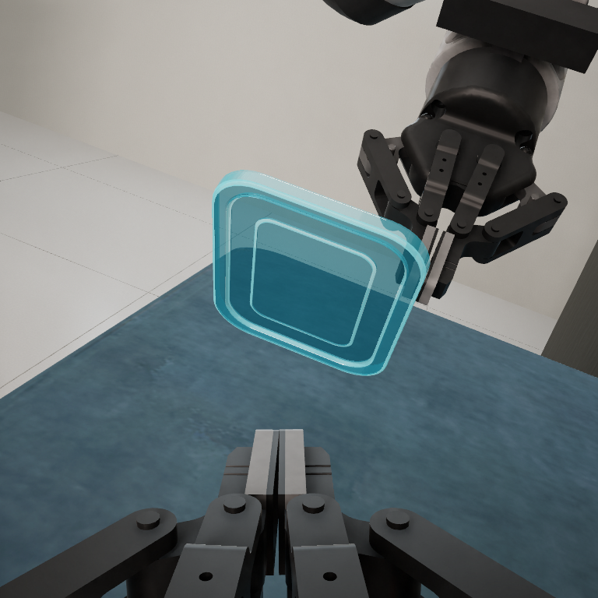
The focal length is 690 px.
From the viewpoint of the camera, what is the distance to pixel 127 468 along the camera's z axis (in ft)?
1.42

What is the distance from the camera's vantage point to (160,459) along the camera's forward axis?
1.471 ft

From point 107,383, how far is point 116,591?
0.628 ft

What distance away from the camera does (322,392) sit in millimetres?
597

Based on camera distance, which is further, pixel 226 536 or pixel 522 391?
pixel 522 391

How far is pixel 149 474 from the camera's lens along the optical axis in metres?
0.43

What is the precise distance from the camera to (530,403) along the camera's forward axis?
2.320ft

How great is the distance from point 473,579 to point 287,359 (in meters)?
0.51

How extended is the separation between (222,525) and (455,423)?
500 mm

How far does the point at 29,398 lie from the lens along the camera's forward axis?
0.47 metres

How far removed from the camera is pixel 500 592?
126mm

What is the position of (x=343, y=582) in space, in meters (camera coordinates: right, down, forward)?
(0.008, 0.050, 0.121)

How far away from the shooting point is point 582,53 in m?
0.39

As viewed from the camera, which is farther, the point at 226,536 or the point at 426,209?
the point at 426,209

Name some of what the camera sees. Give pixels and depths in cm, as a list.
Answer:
- teal lid [272,261]: 38.4 cm

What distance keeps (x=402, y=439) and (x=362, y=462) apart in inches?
2.45

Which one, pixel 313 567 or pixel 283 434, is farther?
pixel 283 434

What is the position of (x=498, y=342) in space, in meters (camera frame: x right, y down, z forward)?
(0.245, 0.054, 0.843)
